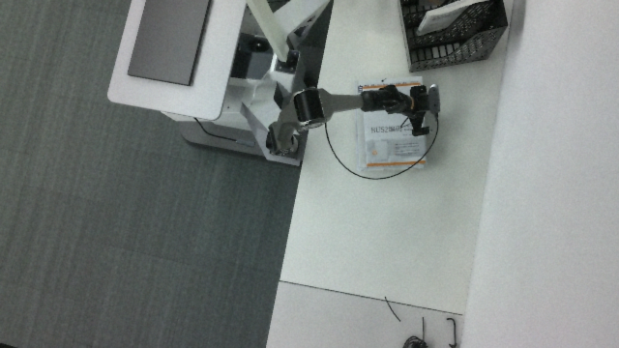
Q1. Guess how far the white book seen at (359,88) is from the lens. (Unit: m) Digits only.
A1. 1.64

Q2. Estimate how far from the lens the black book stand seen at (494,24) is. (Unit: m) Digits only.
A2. 1.51

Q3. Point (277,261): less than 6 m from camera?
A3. yes

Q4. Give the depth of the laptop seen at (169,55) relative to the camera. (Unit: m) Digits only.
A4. 1.73

